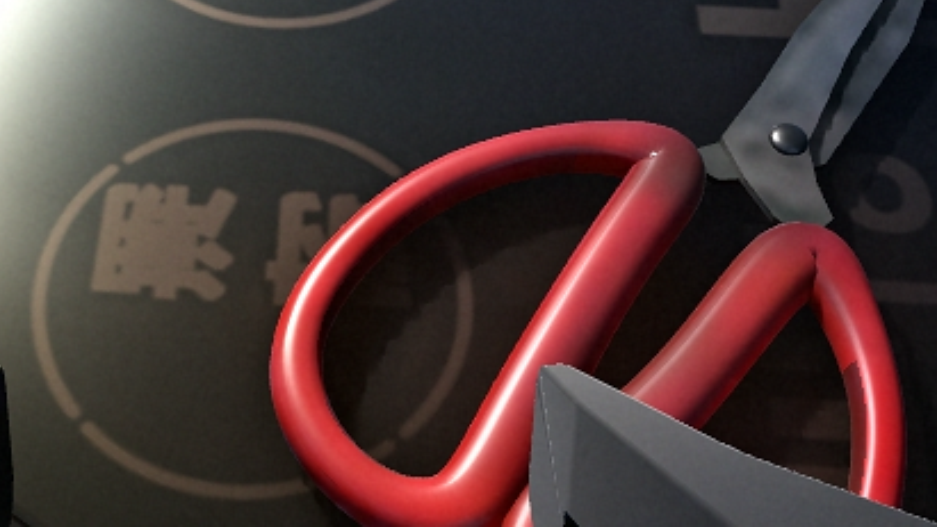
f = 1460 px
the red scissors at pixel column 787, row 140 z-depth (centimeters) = 22.2
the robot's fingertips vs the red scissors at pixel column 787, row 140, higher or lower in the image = lower
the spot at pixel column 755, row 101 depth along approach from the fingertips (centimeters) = 10.1
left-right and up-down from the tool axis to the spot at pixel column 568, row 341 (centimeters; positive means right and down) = 4.0, 2.9
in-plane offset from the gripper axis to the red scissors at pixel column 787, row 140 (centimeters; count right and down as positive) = 7.8, 1.1
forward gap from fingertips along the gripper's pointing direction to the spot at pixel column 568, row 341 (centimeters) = 6.3
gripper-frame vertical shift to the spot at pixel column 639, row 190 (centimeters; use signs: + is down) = 1.6
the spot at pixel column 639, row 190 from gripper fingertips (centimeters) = 10.1
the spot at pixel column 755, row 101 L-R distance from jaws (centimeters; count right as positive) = 7.5
